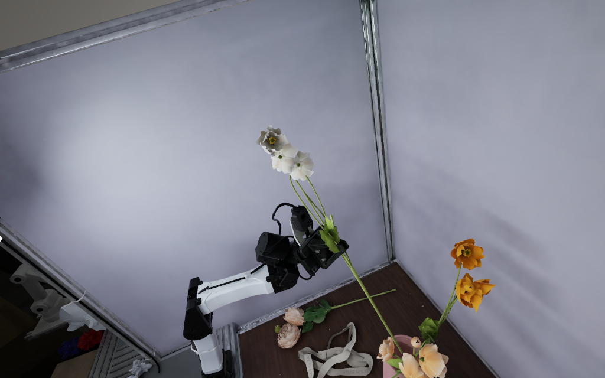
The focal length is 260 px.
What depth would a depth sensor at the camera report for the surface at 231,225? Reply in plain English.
85.7 centimeters, roughly.
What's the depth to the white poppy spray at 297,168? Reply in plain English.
Roughly 48.4 centimeters.
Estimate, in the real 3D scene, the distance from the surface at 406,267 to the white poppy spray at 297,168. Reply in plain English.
It's about 83.9 centimeters.
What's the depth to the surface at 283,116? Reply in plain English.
Roughly 73.8 centimeters.
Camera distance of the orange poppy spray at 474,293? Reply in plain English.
The camera is 47.8 centimeters from the orange poppy spray at 474,293.
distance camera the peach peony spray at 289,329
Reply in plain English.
Roughly 94.3 centimeters.
